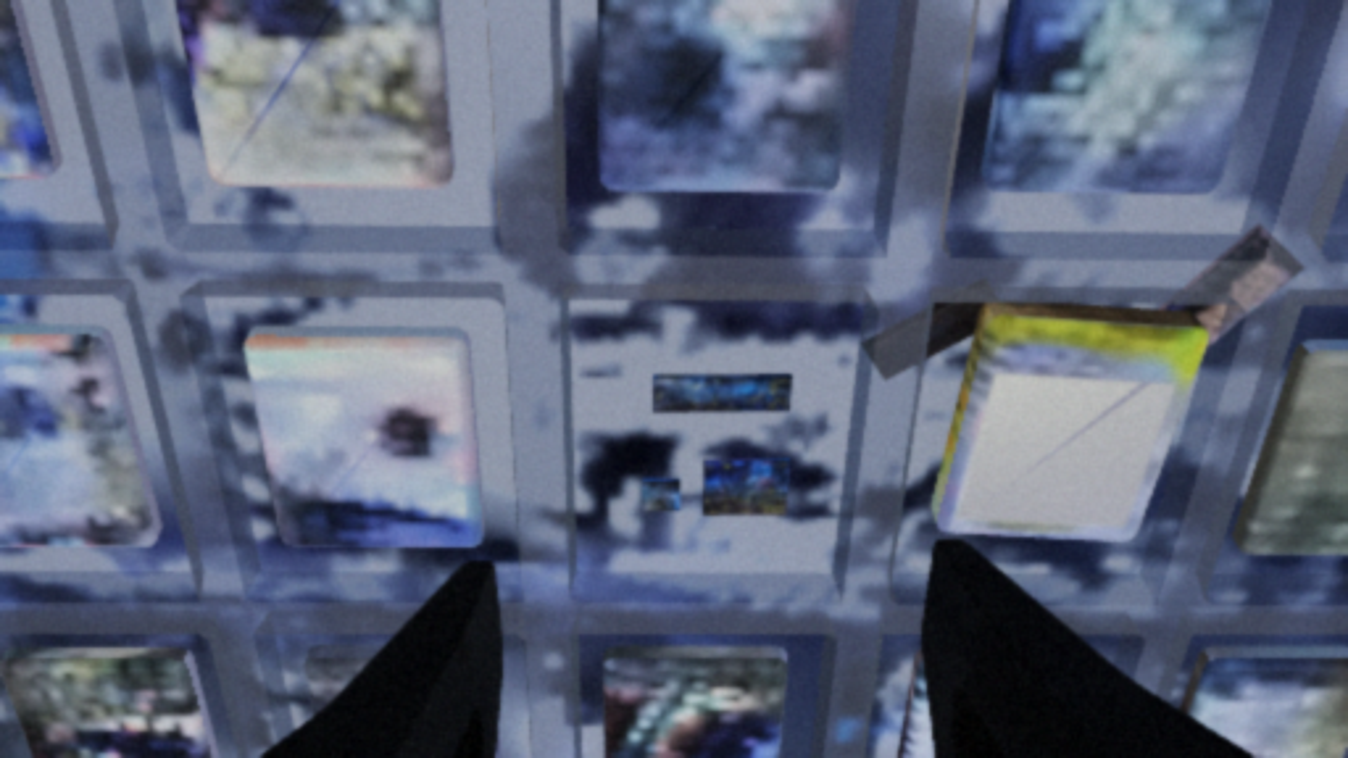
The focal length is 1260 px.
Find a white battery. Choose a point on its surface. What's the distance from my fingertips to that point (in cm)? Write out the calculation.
Where the fingertips would meet: pixel (712, 595), depth ≈ 13.0 cm
White battery: pixel (1062, 456), depth ≈ 15.4 cm
Forward = object depth − fingertip depth = 15.4 − 13.0 = 2.4 cm
Right of the fingertips ≈ 4.3 cm
Down from the fingertips ≈ -1.3 cm
Straight-line distance = √(forward² + right² + down²) = √(2.4² + 4.3² + (-1.3)²) = 5.1 cm
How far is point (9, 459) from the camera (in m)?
0.156
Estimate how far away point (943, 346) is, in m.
0.152
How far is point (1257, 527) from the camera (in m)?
0.166
